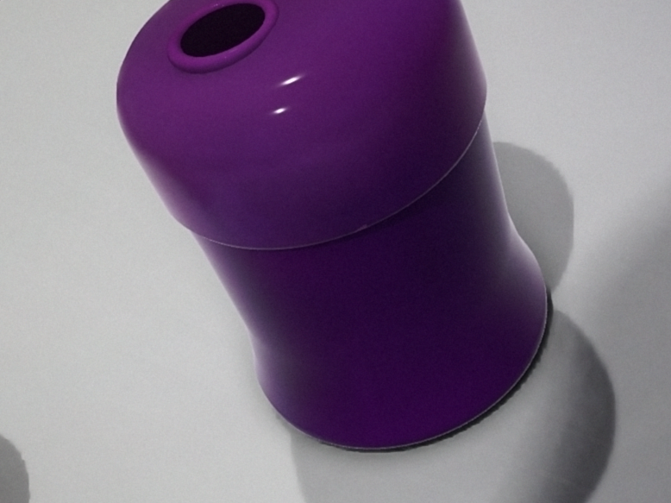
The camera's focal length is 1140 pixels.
In this photo, of point column 346, row 136 and point column 528, row 317, the one closer to the camera is point column 346, row 136.
Point column 132, row 148 appears at a camera distance of 137 millimetres.
Measured in 3D, the distance from point column 310, row 292 to point column 245, row 197 is 18 millimetres.
Ranking point column 245, row 197 and point column 473, row 346 by depth, the farther comes out as point column 473, row 346.
